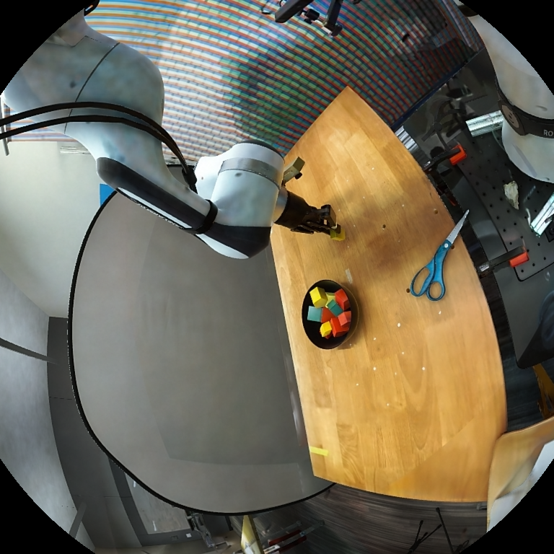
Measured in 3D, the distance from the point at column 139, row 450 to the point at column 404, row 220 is 112.1 cm.
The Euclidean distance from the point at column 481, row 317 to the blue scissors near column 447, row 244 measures 15.2 cm.
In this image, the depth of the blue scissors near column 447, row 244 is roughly 34.7 cm.
